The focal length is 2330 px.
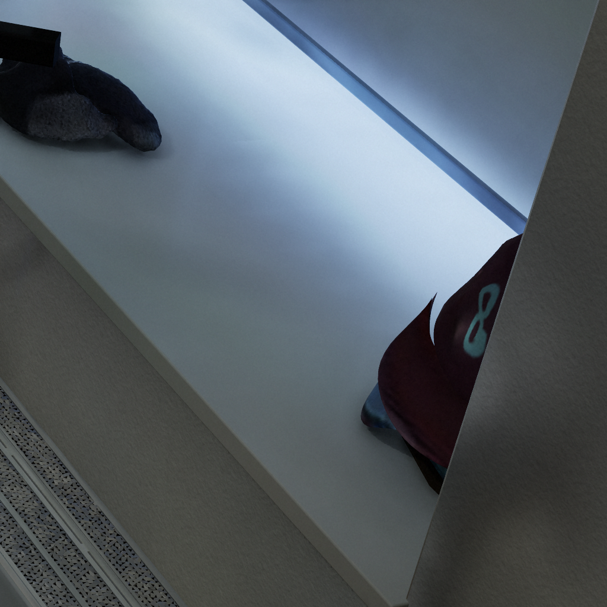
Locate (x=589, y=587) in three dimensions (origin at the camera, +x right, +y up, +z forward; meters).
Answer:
(0.169, -0.168, 1.373)

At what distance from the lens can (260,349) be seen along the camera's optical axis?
1.760m

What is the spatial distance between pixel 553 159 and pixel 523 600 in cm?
27.3

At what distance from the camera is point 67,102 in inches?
77.49

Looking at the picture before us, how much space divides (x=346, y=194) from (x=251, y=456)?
1.477ft

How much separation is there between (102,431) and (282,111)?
44.8 cm

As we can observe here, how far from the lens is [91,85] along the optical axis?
6.630 feet

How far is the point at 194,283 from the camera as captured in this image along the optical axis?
5.989 feet

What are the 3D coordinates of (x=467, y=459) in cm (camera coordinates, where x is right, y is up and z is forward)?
(10.3, -9.8, 145.6)

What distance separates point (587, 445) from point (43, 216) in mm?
643

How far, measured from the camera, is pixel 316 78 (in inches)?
88.01

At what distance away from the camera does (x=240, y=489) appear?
167.3cm

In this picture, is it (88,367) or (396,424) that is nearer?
(396,424)

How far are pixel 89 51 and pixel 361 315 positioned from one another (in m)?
0.470

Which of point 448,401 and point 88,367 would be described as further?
point 88,367

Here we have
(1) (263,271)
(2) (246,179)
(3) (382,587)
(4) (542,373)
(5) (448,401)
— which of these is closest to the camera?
(4) (542,373)

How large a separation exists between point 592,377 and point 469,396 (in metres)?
0.279

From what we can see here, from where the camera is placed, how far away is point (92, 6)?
7.408ft

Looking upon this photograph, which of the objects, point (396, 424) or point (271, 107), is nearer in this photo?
point (396, 424)

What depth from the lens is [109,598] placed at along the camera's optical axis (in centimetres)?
173.3

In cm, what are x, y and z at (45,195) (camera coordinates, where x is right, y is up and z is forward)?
(-21.0, 8.8, 189.3)

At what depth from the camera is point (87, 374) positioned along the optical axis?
6.035 feet

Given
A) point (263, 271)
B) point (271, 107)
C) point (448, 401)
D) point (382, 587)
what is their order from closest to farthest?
point (382, 587) → point (448, 401) → point (263, 271) → point (271, 107)
